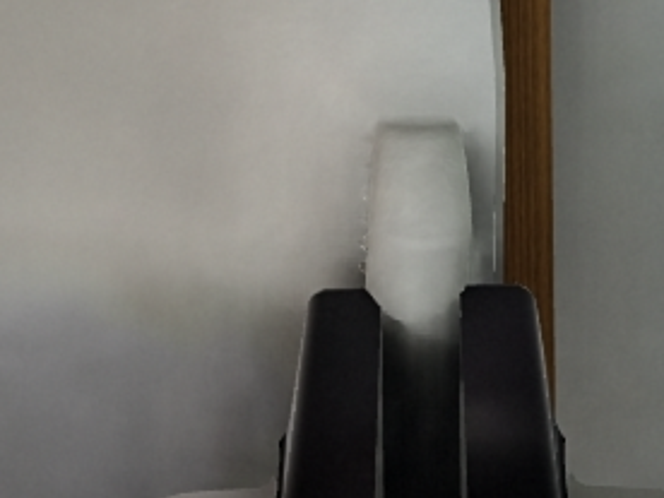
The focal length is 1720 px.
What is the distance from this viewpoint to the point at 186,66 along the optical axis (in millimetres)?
157

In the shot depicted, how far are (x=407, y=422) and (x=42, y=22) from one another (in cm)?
5.0

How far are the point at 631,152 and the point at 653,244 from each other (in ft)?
0.040

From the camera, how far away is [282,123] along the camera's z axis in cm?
15.5

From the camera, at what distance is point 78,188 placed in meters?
0.160

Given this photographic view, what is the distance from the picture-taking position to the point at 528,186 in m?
0.173

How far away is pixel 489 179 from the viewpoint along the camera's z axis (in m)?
0.153

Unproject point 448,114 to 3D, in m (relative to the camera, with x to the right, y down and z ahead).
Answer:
(0.010, -0.012, 0.151)

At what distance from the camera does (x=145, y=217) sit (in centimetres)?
16.0

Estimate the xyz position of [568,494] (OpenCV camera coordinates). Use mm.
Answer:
(17, 17, 124)

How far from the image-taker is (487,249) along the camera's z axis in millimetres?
153

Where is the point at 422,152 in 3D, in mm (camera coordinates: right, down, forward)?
(8, -8, 146)

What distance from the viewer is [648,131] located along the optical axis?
0.206 m

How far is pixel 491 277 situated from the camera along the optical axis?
15.4 centimetres

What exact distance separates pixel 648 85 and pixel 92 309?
77 mm
